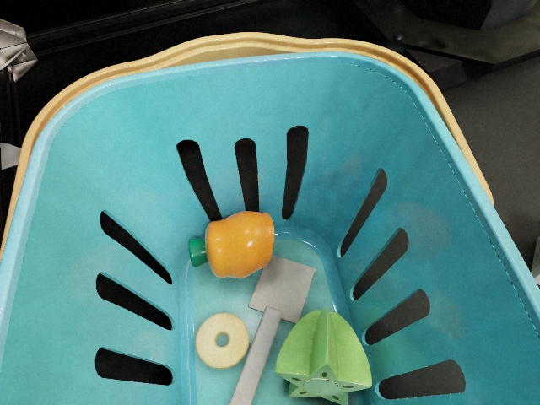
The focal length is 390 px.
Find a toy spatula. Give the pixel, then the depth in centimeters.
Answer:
[272,293], 25.4 centimeters

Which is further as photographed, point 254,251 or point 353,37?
point 353,37

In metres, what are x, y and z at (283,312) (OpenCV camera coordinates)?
(0.009, 0.070, 0.247)

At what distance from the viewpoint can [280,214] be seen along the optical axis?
269 mm

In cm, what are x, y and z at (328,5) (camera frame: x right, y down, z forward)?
(6.6, -22.2, 43.4)

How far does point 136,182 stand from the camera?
216 millimetres

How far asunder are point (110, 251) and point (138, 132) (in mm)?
63

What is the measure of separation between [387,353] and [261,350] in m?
0.07

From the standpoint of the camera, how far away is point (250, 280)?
0.26 metres

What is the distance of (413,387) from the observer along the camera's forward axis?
0.745 feet

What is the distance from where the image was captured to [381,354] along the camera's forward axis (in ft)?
0.69

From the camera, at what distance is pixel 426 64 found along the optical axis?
312 millimetres

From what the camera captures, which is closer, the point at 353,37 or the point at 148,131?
the point at 148,131

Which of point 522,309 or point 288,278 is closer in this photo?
point 522,309

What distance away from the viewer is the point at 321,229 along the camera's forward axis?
27.1cm

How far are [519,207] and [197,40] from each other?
0.26m

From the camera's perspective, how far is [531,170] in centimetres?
30.7

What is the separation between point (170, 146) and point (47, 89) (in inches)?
9.36
